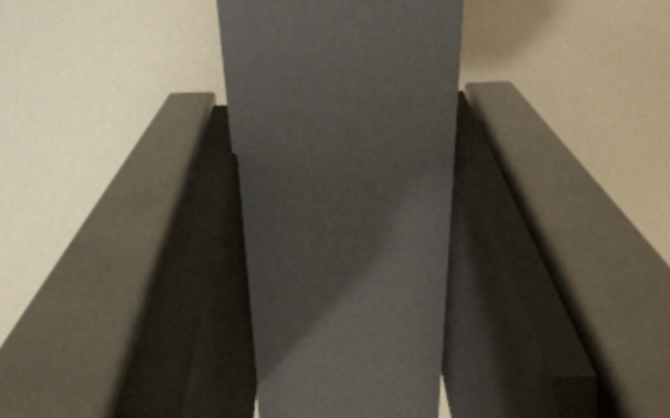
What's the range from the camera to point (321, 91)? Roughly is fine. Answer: 2 in
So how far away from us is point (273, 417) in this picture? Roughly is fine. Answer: 3 in
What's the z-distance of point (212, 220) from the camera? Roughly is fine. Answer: 2 in
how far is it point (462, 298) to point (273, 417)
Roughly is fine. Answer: 1 in
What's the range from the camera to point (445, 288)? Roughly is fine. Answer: 3 in
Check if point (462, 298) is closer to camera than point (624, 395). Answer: no
